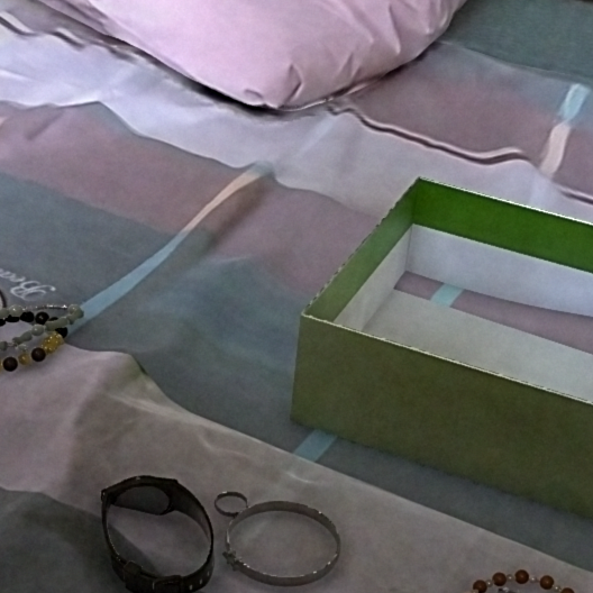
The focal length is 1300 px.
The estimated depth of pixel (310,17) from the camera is 113.8 centimeters.
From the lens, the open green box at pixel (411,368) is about 70.4 centimeters away.
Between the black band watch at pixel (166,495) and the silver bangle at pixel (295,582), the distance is 8.2 centimeters.
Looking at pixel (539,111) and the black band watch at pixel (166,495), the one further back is pixel (539,111).
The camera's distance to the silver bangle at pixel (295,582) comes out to 63.5 centimeters.
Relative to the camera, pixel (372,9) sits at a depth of 117.8 centimeters.
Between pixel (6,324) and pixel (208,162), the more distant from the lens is pixel (208,162).
